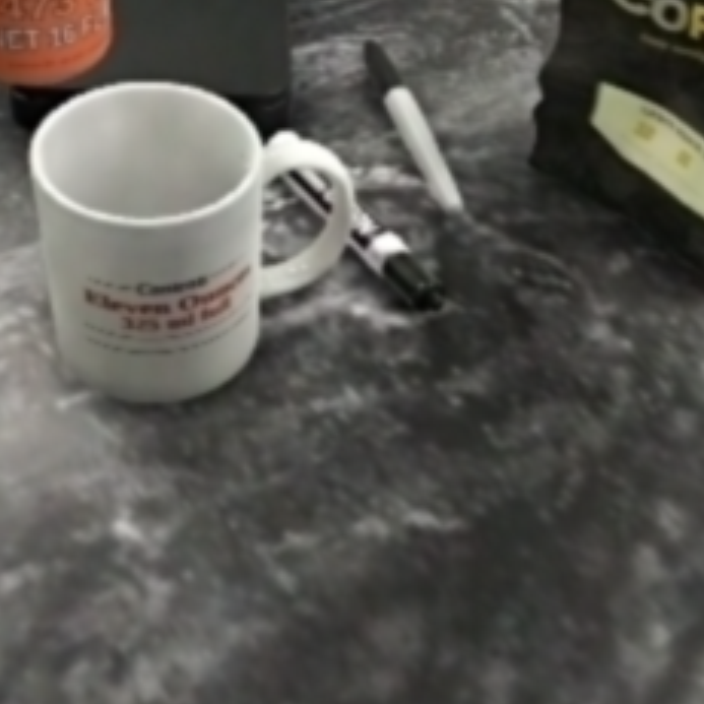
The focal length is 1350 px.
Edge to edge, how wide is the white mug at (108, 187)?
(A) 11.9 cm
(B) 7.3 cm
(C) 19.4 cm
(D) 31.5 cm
(A) 11.9 cm
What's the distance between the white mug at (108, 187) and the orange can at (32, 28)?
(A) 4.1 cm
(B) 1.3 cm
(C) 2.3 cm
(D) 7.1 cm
(D) 7.1 cm
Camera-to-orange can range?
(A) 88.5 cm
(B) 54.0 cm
(B) 54.0 cm
